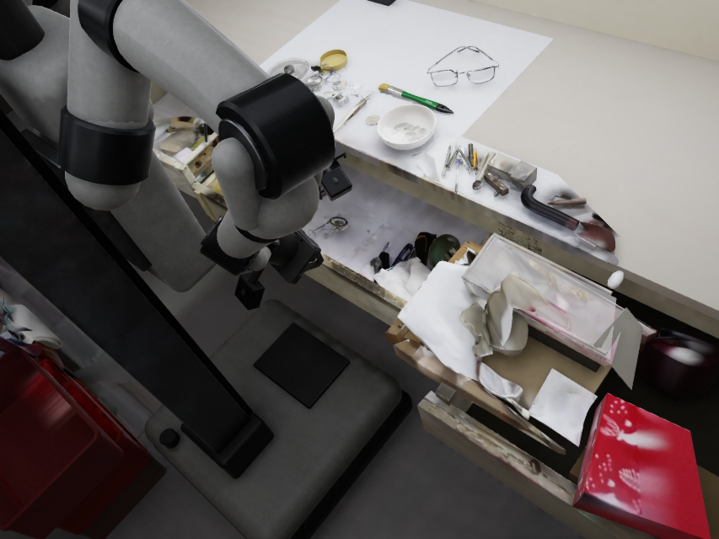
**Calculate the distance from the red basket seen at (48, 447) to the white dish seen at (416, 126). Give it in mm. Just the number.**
1101

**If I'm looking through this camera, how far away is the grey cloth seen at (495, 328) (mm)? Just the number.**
839

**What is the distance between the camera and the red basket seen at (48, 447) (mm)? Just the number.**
1404

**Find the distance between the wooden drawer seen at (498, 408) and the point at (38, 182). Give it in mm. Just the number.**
658

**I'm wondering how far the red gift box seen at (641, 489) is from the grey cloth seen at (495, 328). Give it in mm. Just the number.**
264

